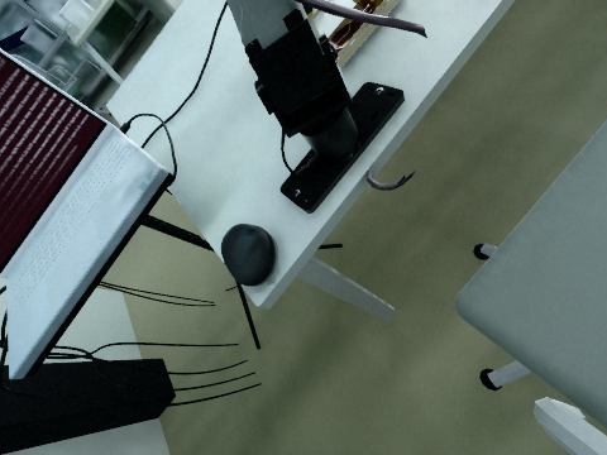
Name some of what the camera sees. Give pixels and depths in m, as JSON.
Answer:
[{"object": "black computer mouse", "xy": [257, 252], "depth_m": 0.337}]

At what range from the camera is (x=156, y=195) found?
1.254 feet

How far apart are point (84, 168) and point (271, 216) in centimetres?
40.4

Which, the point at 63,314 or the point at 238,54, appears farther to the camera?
the point at 238,54

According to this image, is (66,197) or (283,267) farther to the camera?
(66,197)

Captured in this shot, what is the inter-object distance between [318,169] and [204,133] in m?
0.34

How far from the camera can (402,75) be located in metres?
0.36

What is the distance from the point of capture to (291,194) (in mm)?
372

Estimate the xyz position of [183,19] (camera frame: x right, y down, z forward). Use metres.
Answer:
(-0.421, -0.733, 0.935)

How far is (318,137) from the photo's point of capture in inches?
12.13

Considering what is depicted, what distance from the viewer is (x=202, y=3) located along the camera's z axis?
896 millimetres

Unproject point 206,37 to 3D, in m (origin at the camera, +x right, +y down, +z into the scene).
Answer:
(-0.280, -0.551, 0.768)

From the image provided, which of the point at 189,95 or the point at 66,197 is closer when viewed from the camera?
the point at 66,197

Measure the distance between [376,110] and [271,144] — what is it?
0.588 ft

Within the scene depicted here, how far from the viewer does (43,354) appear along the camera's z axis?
1.233ft

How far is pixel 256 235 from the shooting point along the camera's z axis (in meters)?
0.35

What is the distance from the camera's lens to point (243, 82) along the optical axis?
569mm

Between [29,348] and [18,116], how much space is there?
0.36 meters
